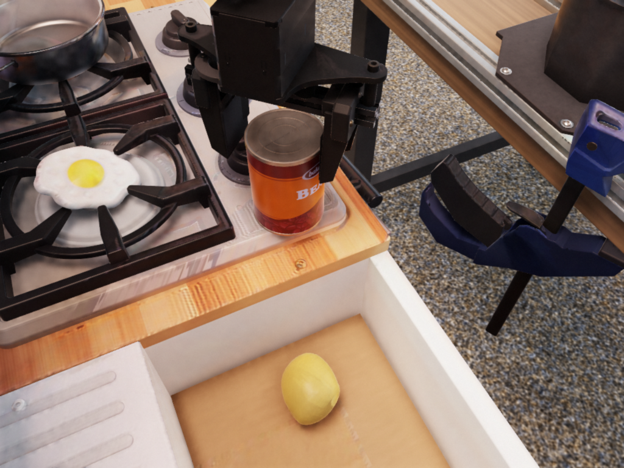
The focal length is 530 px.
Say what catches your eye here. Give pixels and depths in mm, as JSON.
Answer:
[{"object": "yellow fruit", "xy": [314, 377], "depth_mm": 332}]

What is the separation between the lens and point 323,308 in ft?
1.199

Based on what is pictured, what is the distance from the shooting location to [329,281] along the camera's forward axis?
34.1 centimetres

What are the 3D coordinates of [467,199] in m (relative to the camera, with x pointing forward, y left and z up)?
(0.415, -0.122, 0.027)

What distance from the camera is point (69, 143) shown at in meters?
0.372

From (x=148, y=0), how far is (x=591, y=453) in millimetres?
818

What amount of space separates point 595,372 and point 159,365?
29.98 inches

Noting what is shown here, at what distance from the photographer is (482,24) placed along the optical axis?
486 millimetres

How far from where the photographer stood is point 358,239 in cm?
33.5

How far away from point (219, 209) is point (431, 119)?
984 millimetres

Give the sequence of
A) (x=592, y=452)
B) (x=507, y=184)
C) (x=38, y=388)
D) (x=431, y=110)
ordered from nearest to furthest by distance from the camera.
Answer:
(x=38, y=388) < (x=592, y=452) < (x=507, y=184) < (x=431, y=110)

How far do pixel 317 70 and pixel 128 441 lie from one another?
197 mm

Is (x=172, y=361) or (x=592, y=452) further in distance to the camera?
(x=592, y=452)

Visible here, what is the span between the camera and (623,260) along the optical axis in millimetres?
355

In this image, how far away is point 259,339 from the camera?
35.8cm

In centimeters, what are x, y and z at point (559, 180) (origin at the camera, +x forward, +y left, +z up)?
(38.7, -18.0, 3.9)

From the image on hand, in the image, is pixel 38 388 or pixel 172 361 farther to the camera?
pixel 172 361

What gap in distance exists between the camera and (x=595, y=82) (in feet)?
1.196
